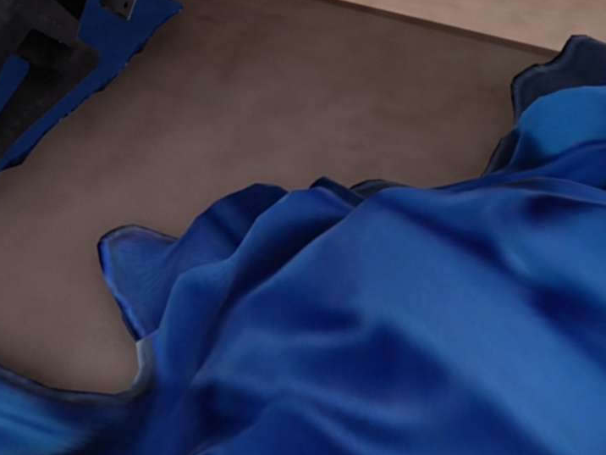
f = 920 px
pixel (208, 435) z-depth (metres) = 0.242
pixel (555, 318) camera depth (metres) = 0.195
distance pixel (578, 75) to pixel (137, 294) (metres) = 0.240
viewer distance to pixel (137, 294) (metres) = 0.341
